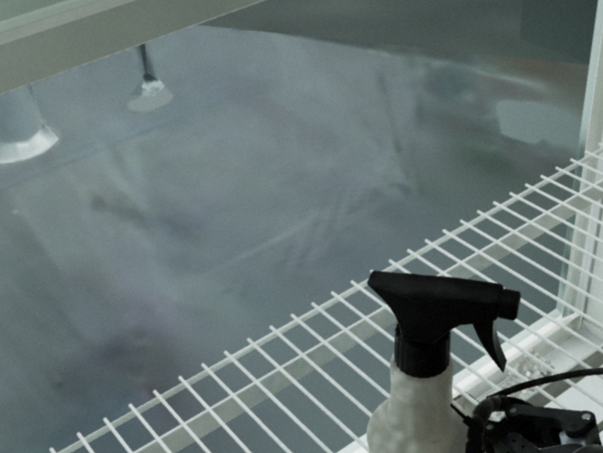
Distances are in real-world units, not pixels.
Query: How far is the spot at (355,342) away from the spot at (420,294)? Answer in a sentence.
Result: As the crow flies, the spot at (355,342) to the spot at (420,294) is 371 millimeters.
Query: Tell me by how much the spot at (577,279) is farther from the camera than the spot at (397,353). Answer in a sentence.
Result: From the camera, the spot at (577,279) is more distant than the spot at (397,353) by 712 millimeters.
Query: Can you tell how far the spot at (420,294) is from the camera? Answer in a sentence.
Result: In camera coordinates, the spot at (420,294) has a depth of 453 millimeters.
Query: Judge whether the spot at (574,257) lies more than 2000 millimeters away from the camera. Answer yes or no.
Result: No.
Query: Camera-wise, the spot at (601,297) or the spot at (355,342), which is closer? Answer in a sentence.
Result: Of the spot at (601,297) and the spot at (355,342), nearest the camera position is the spot at (355,342).
